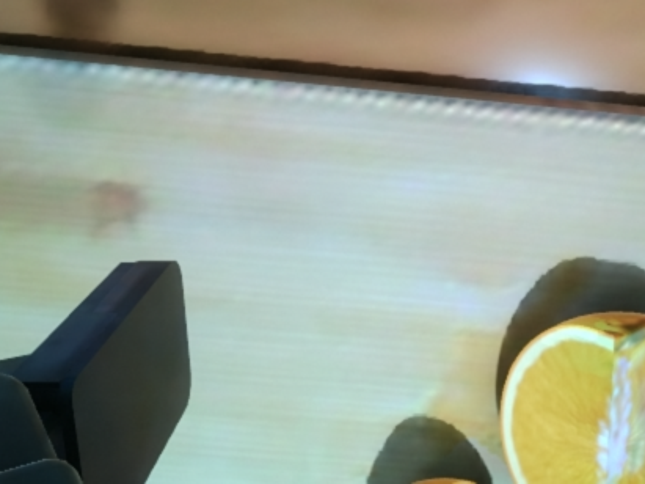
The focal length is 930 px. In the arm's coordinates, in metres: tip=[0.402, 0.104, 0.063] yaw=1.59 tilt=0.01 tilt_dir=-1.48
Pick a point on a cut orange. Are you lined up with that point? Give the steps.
Cut orange: pixel (628, 420)
Going straight down, the gripper lands at: (457, 106)
Gap right in the image: about 0.050 m
Gap up in the image: about -0.086 m
Image right, in the arm's axes = (cos(yaw), sin(yaw)) = (cos(1.59), sin(1.59)) = (-0.019, 1.000)
Image up, in the arm's axes = (-sin(yaw), cos(yaw)) = (-1.000, -0.019)
Move = gap right * image right + gap up * image up = 0.050 * (-0.019, 1.000) + (-0.086) * (-1.000, -0.019) = (0.085, 0.052) m
Goal = tip + move = (0.402, 0.104) + (0.085, 0.052) = (0.487, 0.156) m
Distance to move = sqrt(0.085^2 + 0.052^2) = 0.100 m
Lined up (within 0.02 m)? 0.100 >= 0.02, so no
